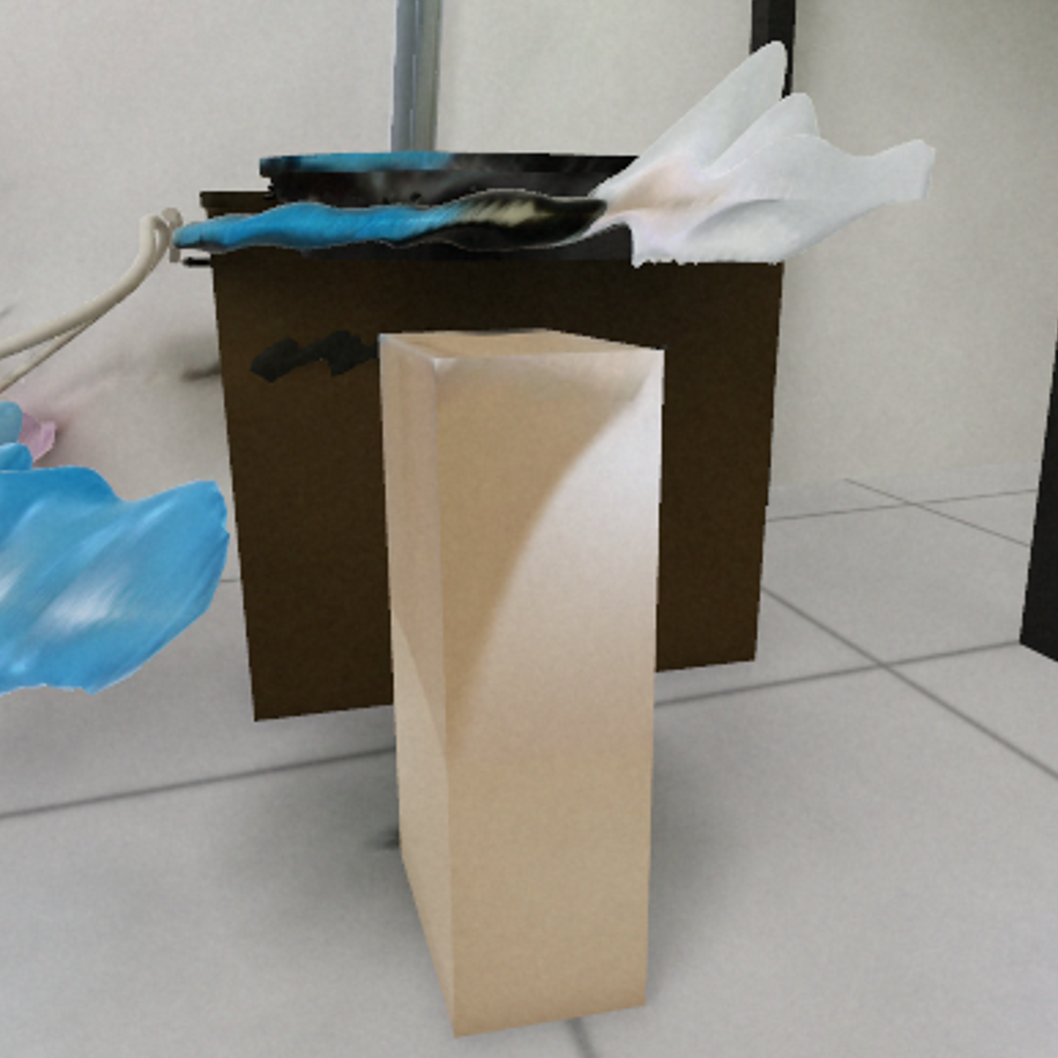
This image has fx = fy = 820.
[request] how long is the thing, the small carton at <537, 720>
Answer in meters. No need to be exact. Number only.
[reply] 0.25
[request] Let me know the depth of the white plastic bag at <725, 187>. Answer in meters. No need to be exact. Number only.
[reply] 0.28
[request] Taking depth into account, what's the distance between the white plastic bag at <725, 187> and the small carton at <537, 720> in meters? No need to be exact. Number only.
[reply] 0.19
